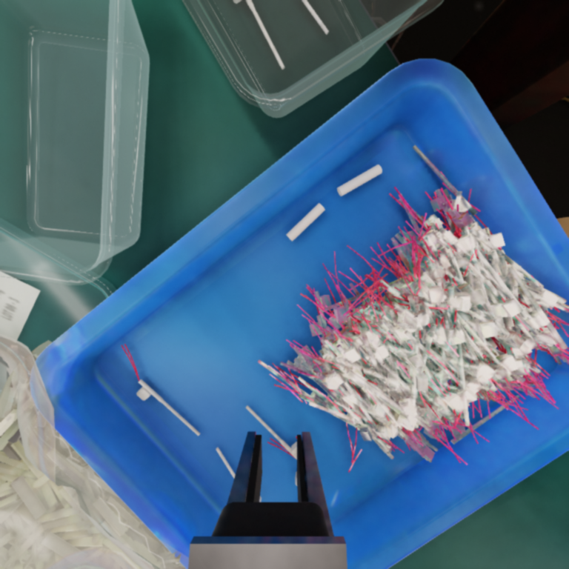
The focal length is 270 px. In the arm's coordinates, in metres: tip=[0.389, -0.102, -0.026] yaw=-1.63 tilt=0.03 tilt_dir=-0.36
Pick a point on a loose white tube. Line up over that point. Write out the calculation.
Loose white tube: pixel (309, 220)
Going straight down, the gripper lands at: (280, 386)
Error right in the picture ≈ 0.021 m
Error up in the picture ≈ 0.124 m
Picture right, in the arm's axes = (cos(yaw), sin(yaw)) = (cos(-1.63), sin(-1.63)) = (-0.059, -0.998)
Picture up, in the arm's axes = (-sin(yaw), cos(yaw)) = (0.998, -0.059)
Move = error right × picture right + error up × picture up = 0.021 × (-0.059, -0.998) + 0.124 × (0.998, -0.059) = (0.123, -0.028) m
Target = tip + move = (0.389, -0.102) + (0.123, -0.028) = (0.512, -0.130) m
Distance to move = √(0.123² + (-0.028)²) = 0.126 m
Lined up to begin with (within 0.02 m)? 0.126 ≥ 0.02, so no
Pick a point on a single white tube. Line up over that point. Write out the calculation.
Single white tube: pixel (355, 183)
Going straight down, the gripper lands at: (280, 386)
Error right in the picture ≈ 0.052 m
Error up in the picture ≈ 0.148 m
Picture right, in the arm's axes = (cos(yaw), sin(yaw)) = (cos(-1.63), sin(-1.63)) = (-0.059, -0.998)
Picture up, in the arm's axes = (-sin(yaw), cos(yaw)) = (0.998, -0.059)
Move = error right × picture right + error up × picture up = 0.052 × (-0.059, -0.998) + 0.148 × (0.998, -0.059) = (0.145, -0.061) m
Target = tip + move = (0.389, -0.102) + (0.145, -0.061) = (0.534, -0.163) m
Distance to move = √(0.145² + (-0.061)²) = 0.157 m
Lined up to begin with (within 0.02 m)? 0.157 ≥ 0.02, so no
